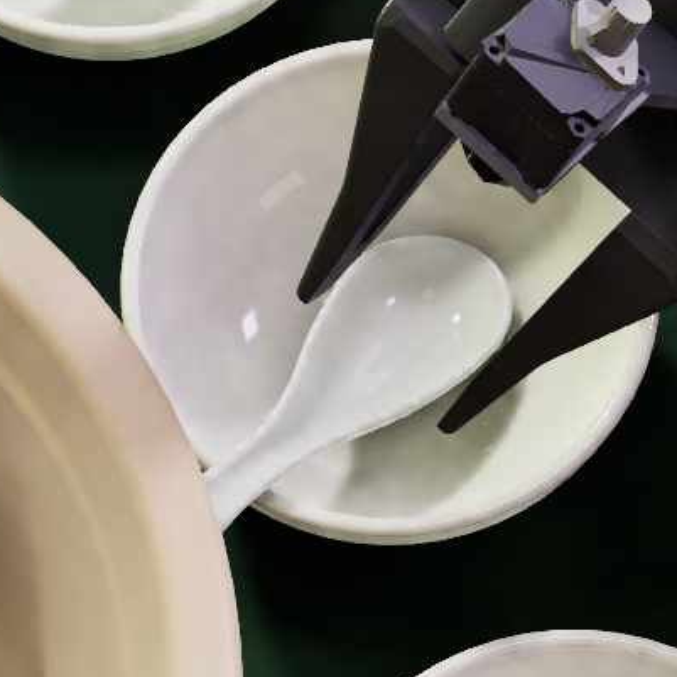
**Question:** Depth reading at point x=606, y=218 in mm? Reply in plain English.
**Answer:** Roughly 1151 mm from the viewpoint.

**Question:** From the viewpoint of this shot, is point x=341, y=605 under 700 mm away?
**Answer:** no

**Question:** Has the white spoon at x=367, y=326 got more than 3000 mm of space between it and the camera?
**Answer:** no

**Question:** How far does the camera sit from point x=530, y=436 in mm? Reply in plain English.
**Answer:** Roughly 1153 mm.

